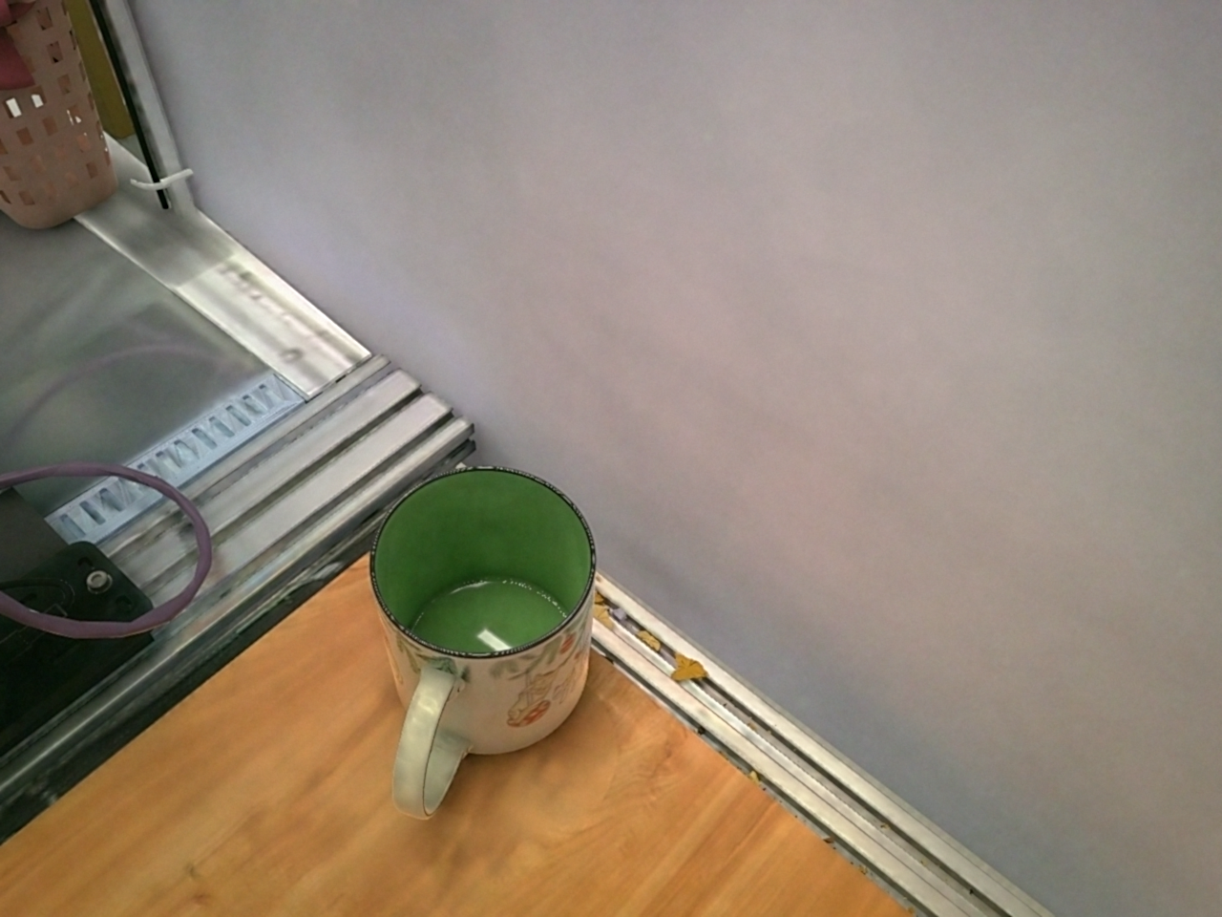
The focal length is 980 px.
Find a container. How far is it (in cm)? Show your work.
Pixel: (458, 644)
Endpoints: (472, 466), (502, 752)
Size in the image = √((502 - 472)² + (752 - 466)²) = 288 px
True size ≈ 14.3 cm
Distance = focal length × true size / size in the image = 980 × 14.3 / 288 = 48.7 cm
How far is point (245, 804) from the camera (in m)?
0.47
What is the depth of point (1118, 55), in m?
0.26
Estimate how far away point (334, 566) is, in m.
0.57
